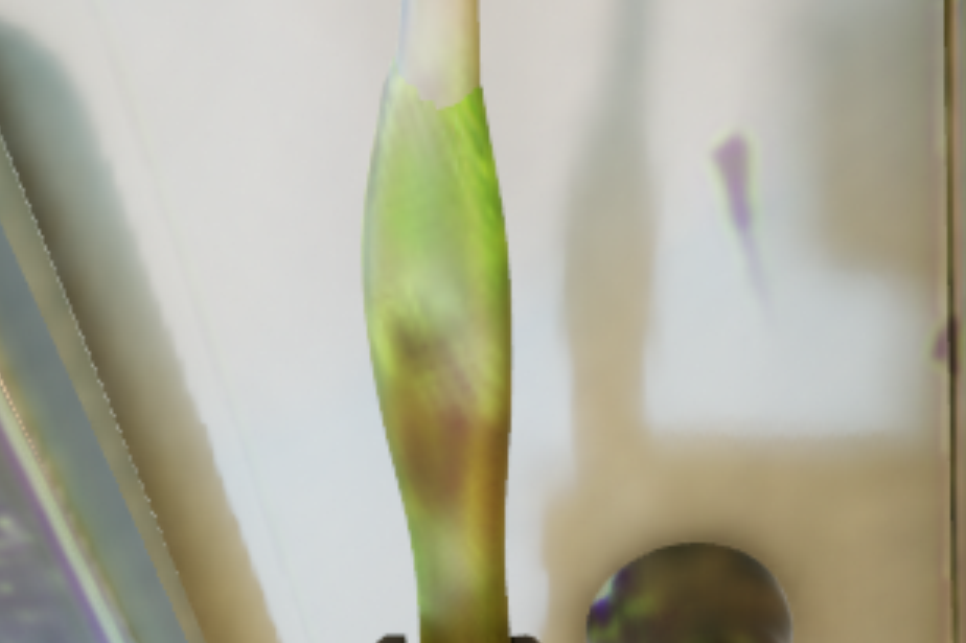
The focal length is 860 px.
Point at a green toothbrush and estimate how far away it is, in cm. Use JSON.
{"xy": [459, 531], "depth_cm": 9.2}
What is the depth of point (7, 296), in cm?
12.1
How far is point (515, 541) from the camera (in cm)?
16.4
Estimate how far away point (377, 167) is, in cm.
8.0
